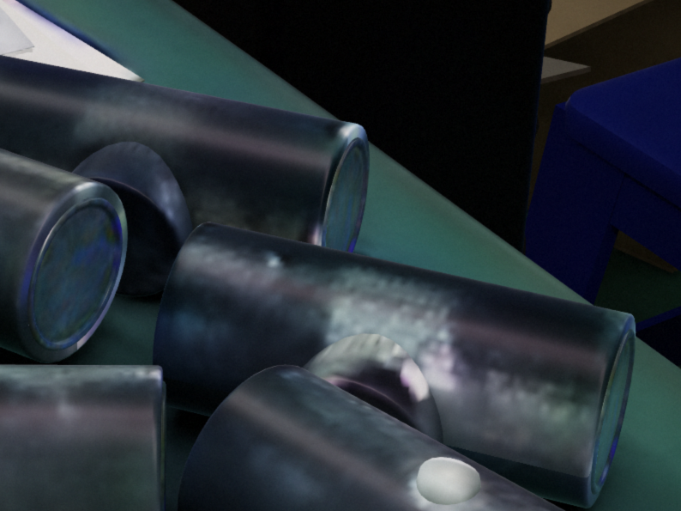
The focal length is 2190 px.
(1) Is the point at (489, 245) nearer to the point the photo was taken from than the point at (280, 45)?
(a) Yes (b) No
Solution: a
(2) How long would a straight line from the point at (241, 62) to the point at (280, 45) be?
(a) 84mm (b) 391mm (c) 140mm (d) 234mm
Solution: d
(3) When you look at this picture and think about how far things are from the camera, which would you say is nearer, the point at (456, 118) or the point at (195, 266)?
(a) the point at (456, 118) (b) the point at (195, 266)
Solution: b
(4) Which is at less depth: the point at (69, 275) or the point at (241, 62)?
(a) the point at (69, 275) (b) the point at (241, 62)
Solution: a
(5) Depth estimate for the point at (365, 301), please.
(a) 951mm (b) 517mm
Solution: b
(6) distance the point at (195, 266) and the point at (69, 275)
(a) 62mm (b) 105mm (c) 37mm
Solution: c
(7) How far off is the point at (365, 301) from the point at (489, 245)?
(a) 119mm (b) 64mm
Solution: a
